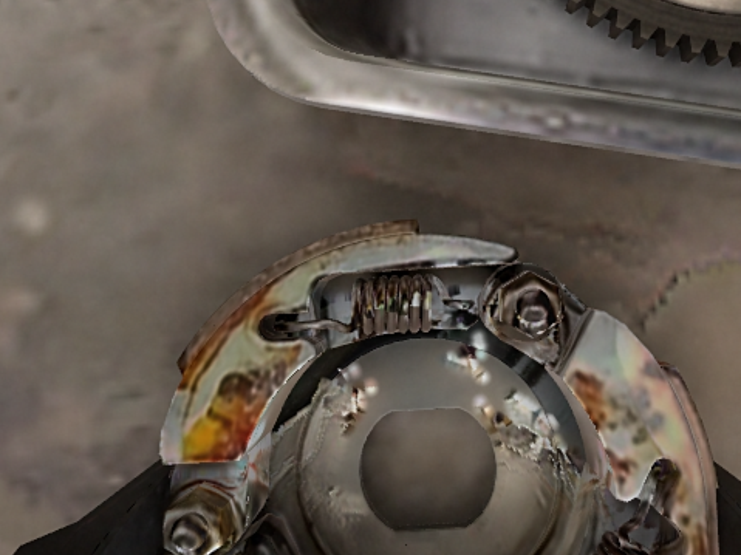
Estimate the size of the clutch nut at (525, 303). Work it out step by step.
Actual size ≈ 1.4 cm
Edge pixels: (525, 263), (525, 343)
Apparent size = 343 − 263 = 80 px
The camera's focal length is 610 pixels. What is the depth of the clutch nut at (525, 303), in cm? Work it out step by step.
Distance = focal length × actual size / apparent size = 610 × 1.4 / 80 = 10.7 cm
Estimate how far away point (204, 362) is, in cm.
10.3
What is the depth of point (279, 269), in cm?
10.6
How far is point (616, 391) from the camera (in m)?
0.103
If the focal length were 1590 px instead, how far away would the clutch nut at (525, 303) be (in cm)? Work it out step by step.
Distance = focal length × actual size / apparent size = 1590 × 1.4 / 80 = 27.8 cm
